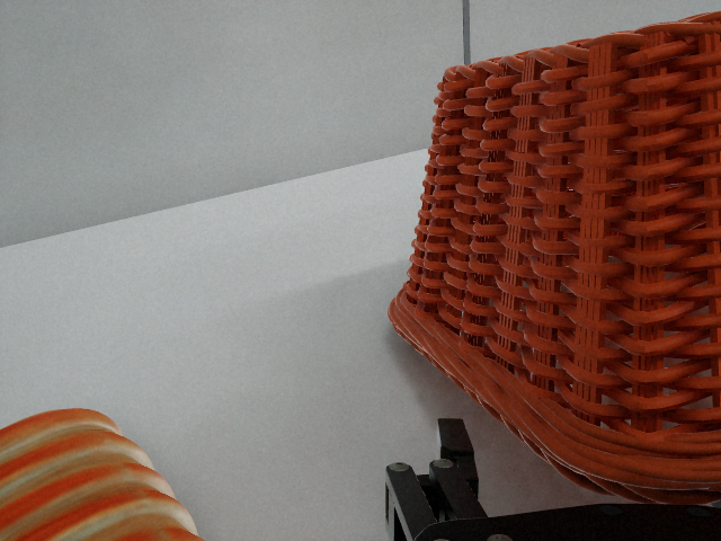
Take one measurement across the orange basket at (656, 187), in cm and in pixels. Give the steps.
Real size ≈ 10.5 cm
Opposite edges: (553, 46), (553, 466)
Size in pixels = 466 − 46 = 420 px
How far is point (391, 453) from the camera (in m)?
0.27
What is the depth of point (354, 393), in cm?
29.6
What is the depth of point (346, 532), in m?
0.24
